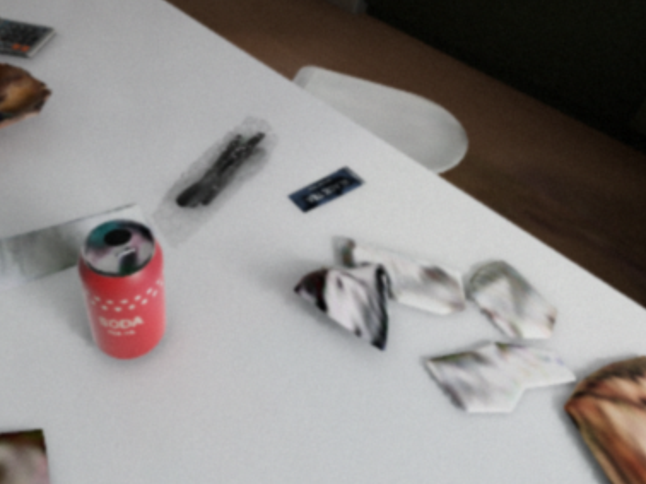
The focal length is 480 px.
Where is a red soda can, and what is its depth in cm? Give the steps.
Position in the image: (110, 295)
Edge pixels: (82, 291), (163, 287)
Span in the image = √((163 − 82)² + (291 − 287)²) = 81 px
Actual span ≈ 6.2 cm
Depth = focal length × actual span / span in the image = 480 × 6.2 / 81 = 36.7 cm
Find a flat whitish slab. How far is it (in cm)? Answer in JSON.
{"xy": [436, 293], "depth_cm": 51.5}
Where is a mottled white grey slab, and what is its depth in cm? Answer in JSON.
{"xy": [518, 312], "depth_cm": 50.7}
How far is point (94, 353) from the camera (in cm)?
43.4
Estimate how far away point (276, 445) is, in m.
0.392
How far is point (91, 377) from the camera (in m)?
0.417
